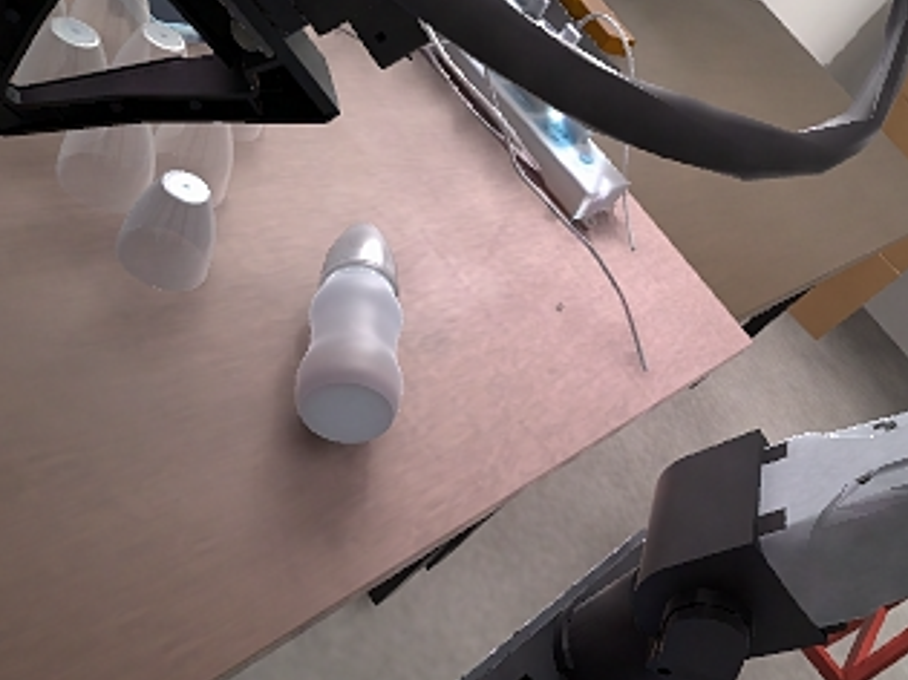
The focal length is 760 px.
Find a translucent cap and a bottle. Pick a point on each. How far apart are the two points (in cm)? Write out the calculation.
Translucent cap: at (154, 246), depth ~ 36.8 cm
Bottle: at (353, 381), depth ~ 35.6 cm
Difference across the image ~ 11.9 cm
Depth difference = 36.8 - 35.6 = 1.2 cm
Total distance = sqrt(difference across the image**2 + depth difference**2) = sqrt(11.9**2 + 1.2**2) = 12.0 cm
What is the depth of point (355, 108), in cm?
57.4
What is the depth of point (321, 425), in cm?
37.8
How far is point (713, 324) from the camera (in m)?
0.707
